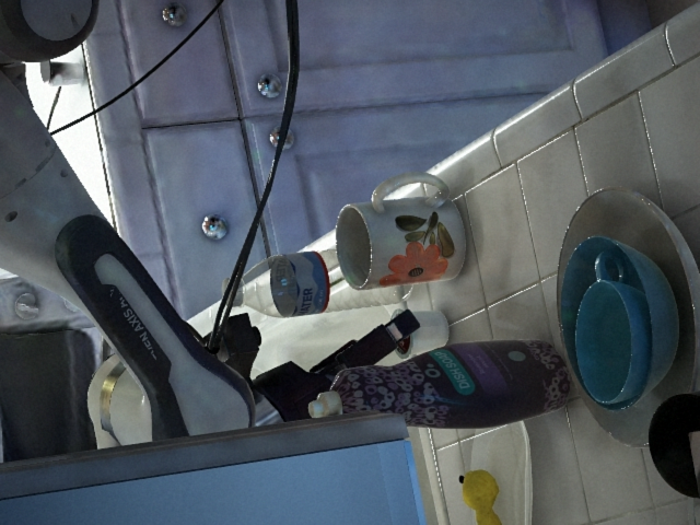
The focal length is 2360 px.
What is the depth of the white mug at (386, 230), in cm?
232.3
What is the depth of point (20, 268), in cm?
201.9
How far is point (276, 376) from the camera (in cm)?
222.1
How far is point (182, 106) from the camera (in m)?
3.242
